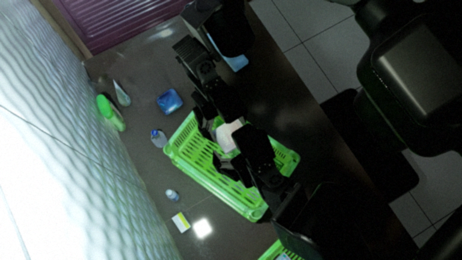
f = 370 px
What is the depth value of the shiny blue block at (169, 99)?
1.187 m
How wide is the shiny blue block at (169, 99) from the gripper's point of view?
0.069 m
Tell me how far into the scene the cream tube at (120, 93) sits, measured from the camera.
1.119 m
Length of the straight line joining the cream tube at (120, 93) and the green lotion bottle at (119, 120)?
0.082 m
